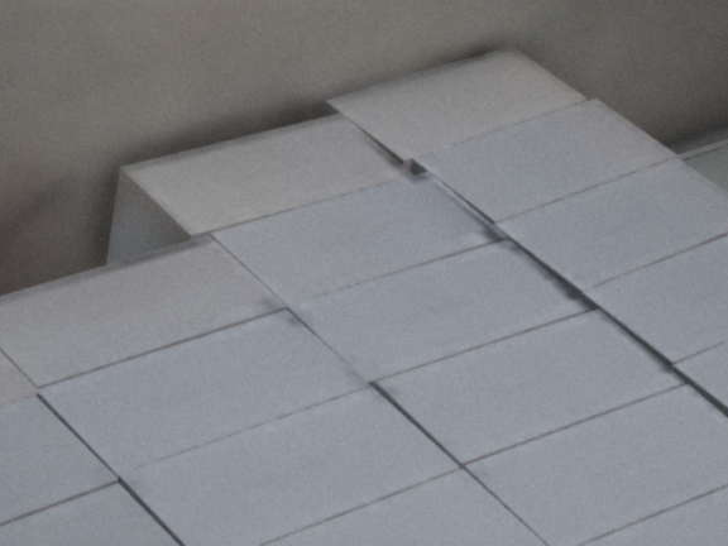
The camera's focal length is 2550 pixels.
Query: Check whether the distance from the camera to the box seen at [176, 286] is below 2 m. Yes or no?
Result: Yes
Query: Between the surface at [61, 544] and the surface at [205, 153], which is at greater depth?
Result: The surface at [205, 153]
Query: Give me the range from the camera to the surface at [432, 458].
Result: 0.818 m
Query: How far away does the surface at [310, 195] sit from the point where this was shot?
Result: 0.931 m
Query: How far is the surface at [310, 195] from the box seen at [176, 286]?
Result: 0.083 m
